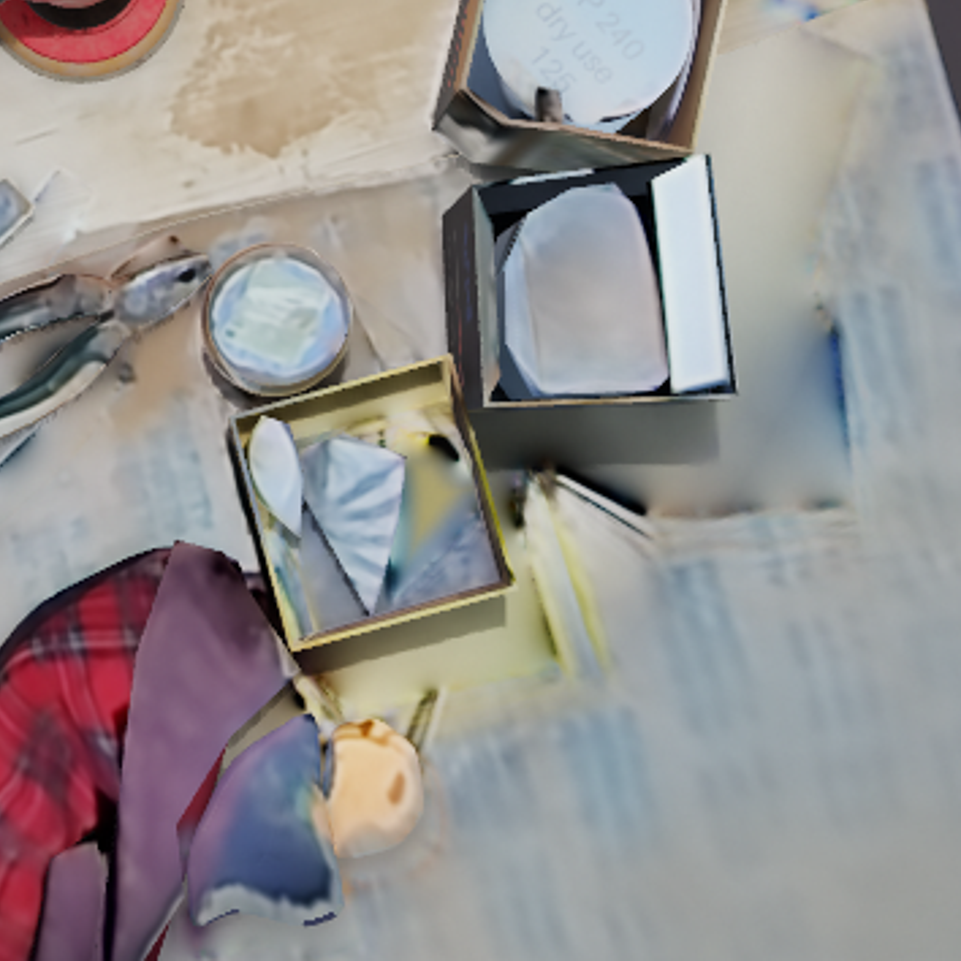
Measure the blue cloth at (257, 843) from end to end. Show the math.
Real size ~ 9.7 cm
Edges: (243, 752), (269, 919)
Apparent size = sqrt((269 - 243)**2 + (919 - 752)**2) = 169 px
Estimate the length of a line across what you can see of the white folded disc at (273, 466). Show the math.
Real size ~ 6.5 cm
Edges: (261, 415), (289, 528)
Apparent size = sqrt((289 - 261)**2 + (528 - 415)**2) = 116 px
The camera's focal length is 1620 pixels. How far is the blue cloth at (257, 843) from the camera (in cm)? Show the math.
Depth = focal length * real size / apparent size = 1620 * 9.7 / 169 = 93.0 cm
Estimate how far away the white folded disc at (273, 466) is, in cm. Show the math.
Depth = focal length * real size / apparent size = 1620 * 6.5 / 116 = 90.8 cm
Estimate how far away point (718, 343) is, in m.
0.848
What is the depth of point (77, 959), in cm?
91.9
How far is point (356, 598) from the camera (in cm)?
93.6
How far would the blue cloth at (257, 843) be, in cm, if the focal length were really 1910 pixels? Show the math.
Depth = focal length * real size / apparent size = 1910 * 9.7 / 169 = 109.6 cm
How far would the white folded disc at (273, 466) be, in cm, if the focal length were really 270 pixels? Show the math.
Depth = focal length * real size / apparent size = 270 * 6.5 / 116 = 15.1 cm
